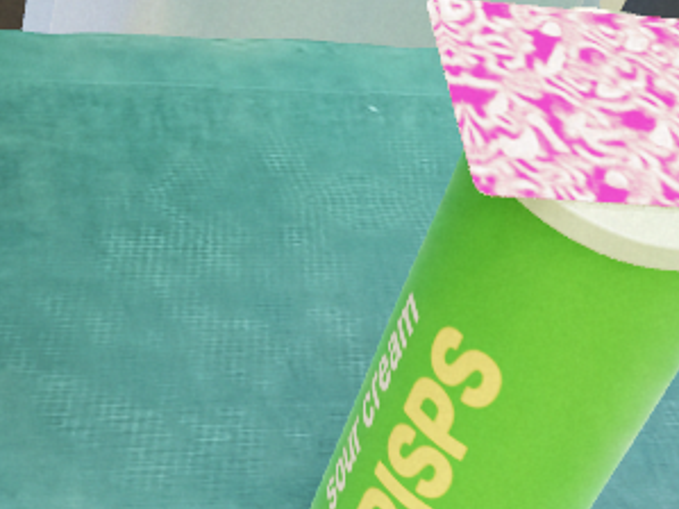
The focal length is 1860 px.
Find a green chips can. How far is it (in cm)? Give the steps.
Pixel: (430, 446)
Opposite edges: (354, 402), (592, 505)
Size in pixels = √((592 - 354)² + (505 - 402)²) = 259 px
Physical size ≈ 6.4 cm
Distance from the camera = focal length × physical size / size in pixels = 1860 × 6.4 / 259 = 46.0 cm
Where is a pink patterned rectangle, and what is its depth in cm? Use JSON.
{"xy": [573, 67], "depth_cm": 39.3}
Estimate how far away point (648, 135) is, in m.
0.39
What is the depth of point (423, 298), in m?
0.42
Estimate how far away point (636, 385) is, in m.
0.41
